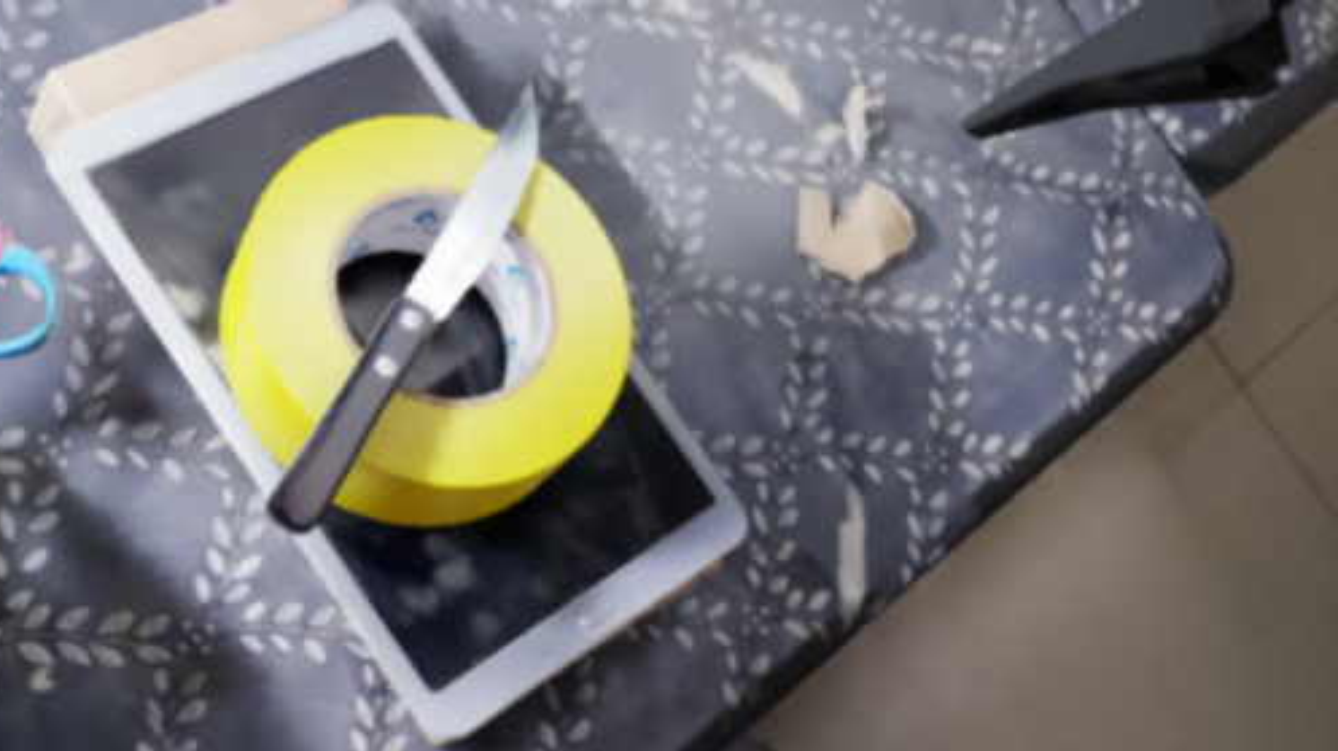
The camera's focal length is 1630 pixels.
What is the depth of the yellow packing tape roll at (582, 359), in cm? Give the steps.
Real size ≈ 12.2 cm
Edges: (427, 524), (605, 232)
Apparent size = sqrt((605 - 427)^2 + (524 - 232)^2) = 342 px
Distance from the camera = focal length * real size / apparent size = 1630 * 12.2 / 342 = 58.1 cm
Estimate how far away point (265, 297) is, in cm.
52.7
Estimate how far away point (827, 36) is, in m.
0.757
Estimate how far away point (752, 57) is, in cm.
74.1
